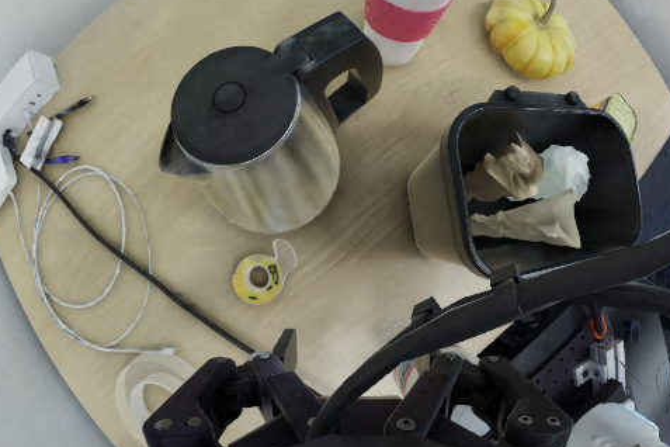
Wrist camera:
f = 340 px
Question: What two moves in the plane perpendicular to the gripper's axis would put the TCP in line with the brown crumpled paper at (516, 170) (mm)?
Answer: The sideways and vertical offset from the gripper's axis to the brown crumpled paper at (516, 170) is 130 mm to the right and 109 mm up.

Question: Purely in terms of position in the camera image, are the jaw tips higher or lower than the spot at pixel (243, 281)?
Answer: The jaw tips are lower in the camera image.

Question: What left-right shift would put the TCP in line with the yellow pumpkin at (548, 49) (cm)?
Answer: Lining my fingers up with the yellow pumpkin at (548, 49) takes a sideways move of 24.9 cm to the right.

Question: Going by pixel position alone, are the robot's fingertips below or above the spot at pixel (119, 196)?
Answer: In the photo, the robot's fingertips are below the spot at pixel (119, 196).

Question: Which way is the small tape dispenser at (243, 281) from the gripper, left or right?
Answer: To bring the tool in line with the small tape dispenser at (243, 281), nudge it left.

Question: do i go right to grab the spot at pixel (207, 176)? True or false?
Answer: False

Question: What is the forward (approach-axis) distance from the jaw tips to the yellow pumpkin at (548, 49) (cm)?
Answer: Ignoring sideways offset, the yellow pumpkin at (548, 49) is ahead of the fingertips along the tool axis by 17.7 cm.

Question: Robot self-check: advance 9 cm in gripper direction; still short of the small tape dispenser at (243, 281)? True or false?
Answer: True

